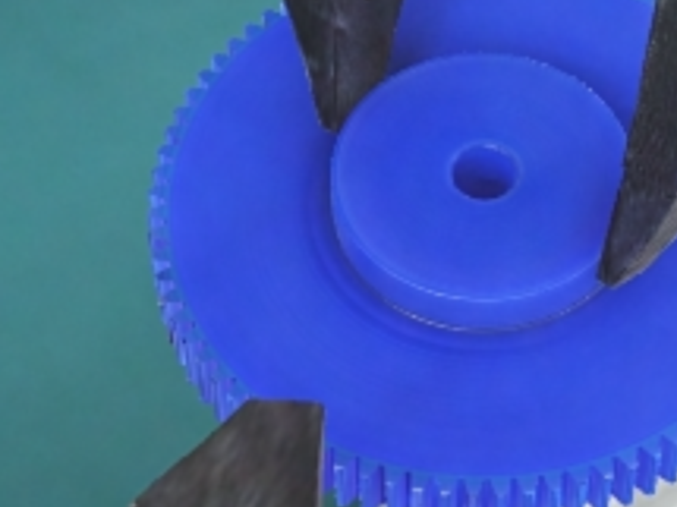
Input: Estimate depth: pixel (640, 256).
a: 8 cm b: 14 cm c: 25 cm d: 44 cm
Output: d: 44 cm
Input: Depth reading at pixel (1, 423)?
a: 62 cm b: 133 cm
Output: a: 62 cm
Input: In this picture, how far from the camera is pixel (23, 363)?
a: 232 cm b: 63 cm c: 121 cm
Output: b: 63 cm
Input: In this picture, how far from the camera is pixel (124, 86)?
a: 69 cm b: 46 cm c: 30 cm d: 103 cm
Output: a: 69 cm
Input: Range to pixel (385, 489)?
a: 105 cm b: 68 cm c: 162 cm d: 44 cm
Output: d: 44 cm
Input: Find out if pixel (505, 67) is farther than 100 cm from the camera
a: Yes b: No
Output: b: No
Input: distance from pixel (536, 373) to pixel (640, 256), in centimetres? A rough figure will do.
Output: 3 cm
